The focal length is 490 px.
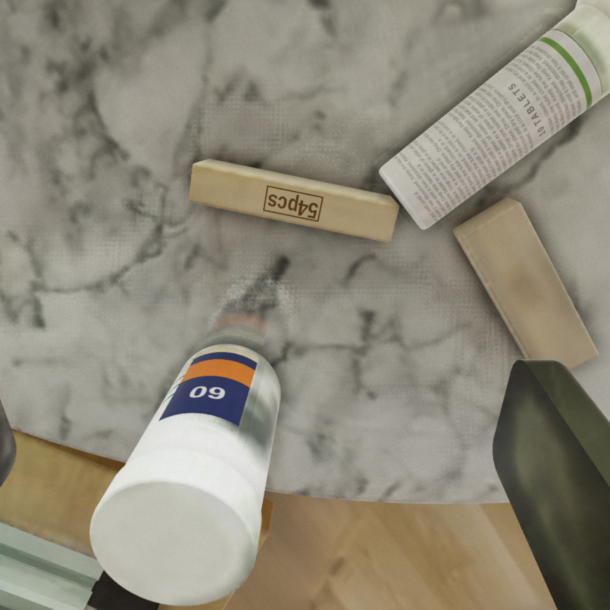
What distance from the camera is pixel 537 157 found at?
189 millimetres

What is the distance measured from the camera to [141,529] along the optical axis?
0.141m

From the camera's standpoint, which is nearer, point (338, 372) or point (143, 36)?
point (143, 36)

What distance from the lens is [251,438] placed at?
0.169 m

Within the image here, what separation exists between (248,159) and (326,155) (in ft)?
0.102

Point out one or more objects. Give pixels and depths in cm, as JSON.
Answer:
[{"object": "wooden block", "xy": [513, 287], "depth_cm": 19.2}, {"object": "white tube", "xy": [437, 168], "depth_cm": 16.5}]

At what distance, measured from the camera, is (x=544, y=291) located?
0.629 ft

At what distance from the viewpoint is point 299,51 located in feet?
0.590

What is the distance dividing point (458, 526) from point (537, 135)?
123.1 centimetres

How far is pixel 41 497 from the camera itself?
0.965ft

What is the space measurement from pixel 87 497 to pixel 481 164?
28.1cm

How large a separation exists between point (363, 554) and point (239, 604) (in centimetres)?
38.1

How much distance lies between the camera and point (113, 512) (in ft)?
0.458

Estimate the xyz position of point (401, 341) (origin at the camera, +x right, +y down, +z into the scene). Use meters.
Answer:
(0.043, 0.016, 0.219)

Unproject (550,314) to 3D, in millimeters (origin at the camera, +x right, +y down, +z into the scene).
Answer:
(98, 4, 195)

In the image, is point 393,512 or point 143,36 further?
point 393,512

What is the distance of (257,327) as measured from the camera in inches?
8.64
